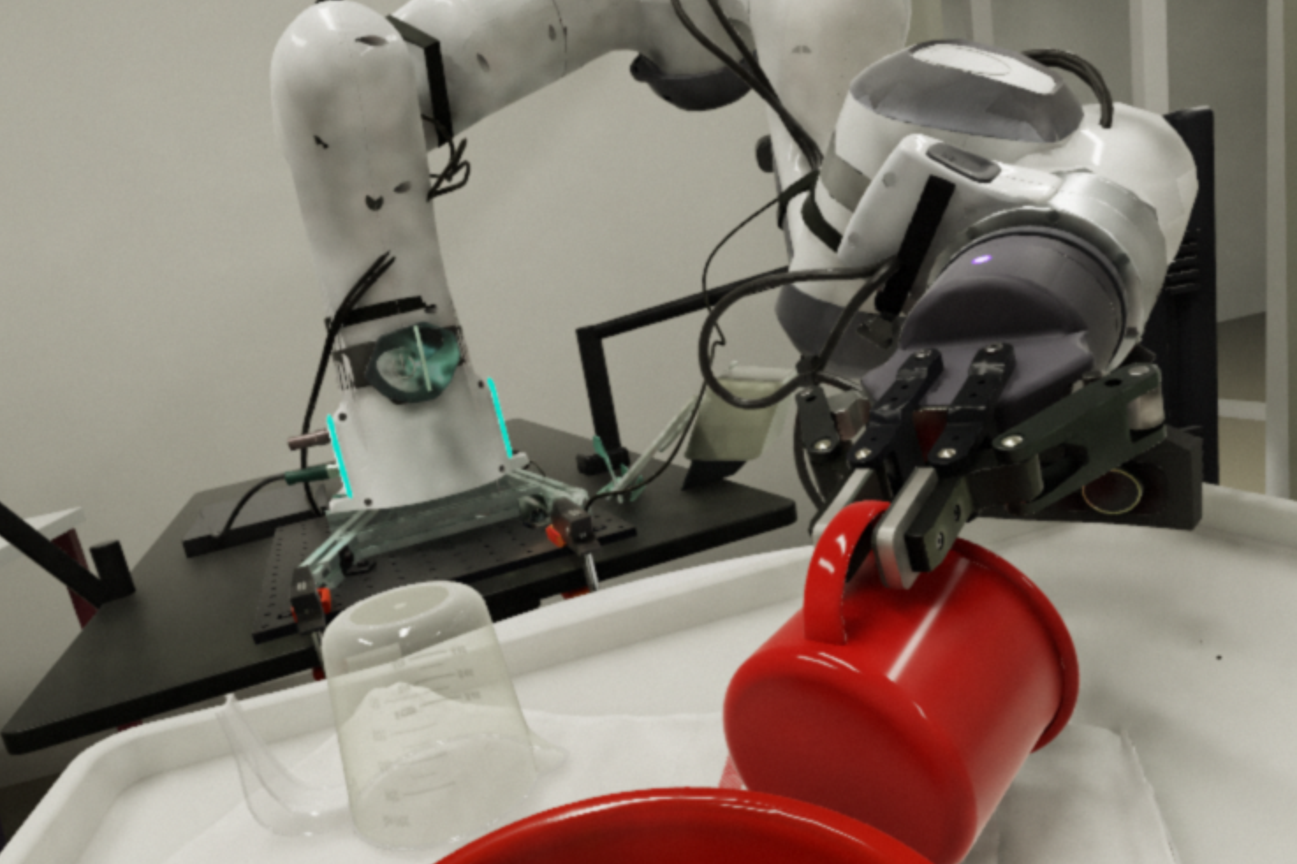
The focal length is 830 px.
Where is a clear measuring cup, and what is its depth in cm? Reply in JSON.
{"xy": [398, 662], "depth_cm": 30.7}
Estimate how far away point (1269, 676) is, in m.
0.337
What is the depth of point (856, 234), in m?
0.388
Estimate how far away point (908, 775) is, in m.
0.225
